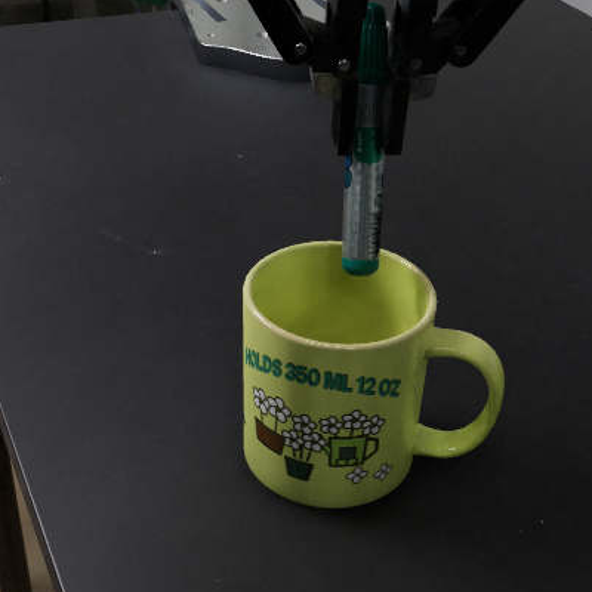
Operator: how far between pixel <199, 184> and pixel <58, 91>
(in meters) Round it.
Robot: My estimate is 0.20 m.
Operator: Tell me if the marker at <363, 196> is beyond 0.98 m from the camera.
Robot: no
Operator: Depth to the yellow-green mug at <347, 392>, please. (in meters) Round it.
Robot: That's 0.44 m.
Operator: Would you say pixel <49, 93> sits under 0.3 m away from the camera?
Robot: no
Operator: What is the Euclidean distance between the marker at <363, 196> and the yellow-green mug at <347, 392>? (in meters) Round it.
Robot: Close to 0.09 m.
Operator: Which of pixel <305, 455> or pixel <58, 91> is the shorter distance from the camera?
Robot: Pixel <305, 455> is closest.
